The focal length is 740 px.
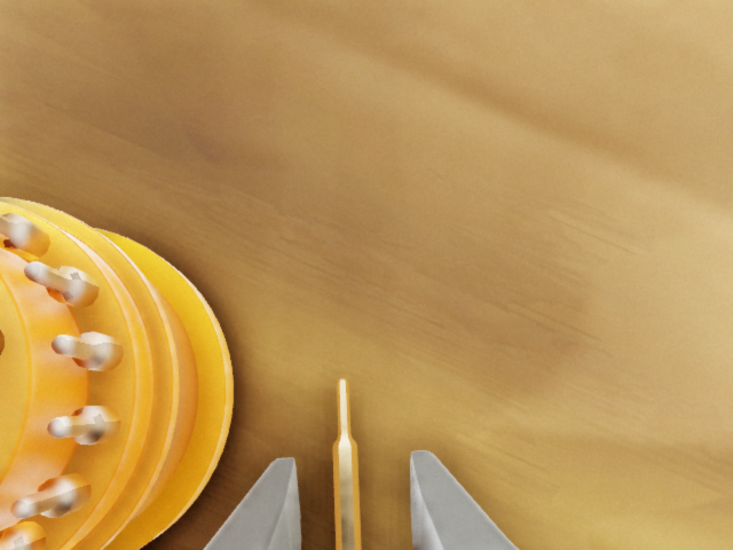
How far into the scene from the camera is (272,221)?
0.429 feet

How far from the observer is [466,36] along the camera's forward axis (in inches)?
5.42

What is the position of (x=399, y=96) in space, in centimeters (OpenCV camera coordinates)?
(0.6, -3.3, 13.5)

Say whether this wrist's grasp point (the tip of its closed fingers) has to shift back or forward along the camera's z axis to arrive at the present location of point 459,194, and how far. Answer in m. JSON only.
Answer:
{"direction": "forward", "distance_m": 0.020}

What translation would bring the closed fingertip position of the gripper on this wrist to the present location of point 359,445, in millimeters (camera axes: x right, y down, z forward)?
(1, -4, 12)

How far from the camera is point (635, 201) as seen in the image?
13.3cm

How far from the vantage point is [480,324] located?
12.8 centimetres

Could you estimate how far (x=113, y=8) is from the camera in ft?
0.451

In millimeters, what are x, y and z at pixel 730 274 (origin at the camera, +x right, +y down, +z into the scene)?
(64, 0, 131)

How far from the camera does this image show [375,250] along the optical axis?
0.428 ft

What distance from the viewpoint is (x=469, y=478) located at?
0.406 feet

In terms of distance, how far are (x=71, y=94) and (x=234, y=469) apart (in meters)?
0.073

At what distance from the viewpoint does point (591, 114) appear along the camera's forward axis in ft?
0.444

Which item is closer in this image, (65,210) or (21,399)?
(21,399)

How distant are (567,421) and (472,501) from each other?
43 millimetres

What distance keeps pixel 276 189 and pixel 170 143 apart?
0.069 feet

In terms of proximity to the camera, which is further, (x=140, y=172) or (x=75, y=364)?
(x=140, y=172)

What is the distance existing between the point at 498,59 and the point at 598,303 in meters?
0.048

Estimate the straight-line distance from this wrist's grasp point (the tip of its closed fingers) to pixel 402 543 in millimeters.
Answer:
17

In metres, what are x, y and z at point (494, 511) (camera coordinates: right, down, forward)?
(0.021, 0.039, 0.123)

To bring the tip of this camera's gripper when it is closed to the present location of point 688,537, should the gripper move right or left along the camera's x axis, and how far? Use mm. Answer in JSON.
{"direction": "right", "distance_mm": 56}

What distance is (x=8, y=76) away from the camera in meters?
0.135

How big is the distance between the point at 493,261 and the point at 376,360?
27 mm

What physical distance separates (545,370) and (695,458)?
29 mm
